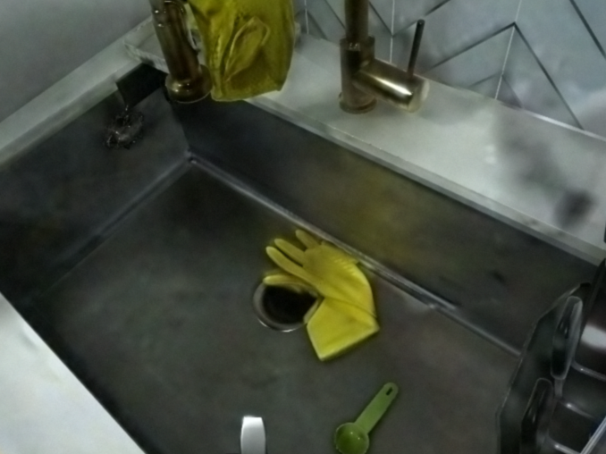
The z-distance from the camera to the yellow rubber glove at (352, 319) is 73 cm.
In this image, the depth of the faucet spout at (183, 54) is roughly 50 cm.
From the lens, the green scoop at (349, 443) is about 64 cm away.
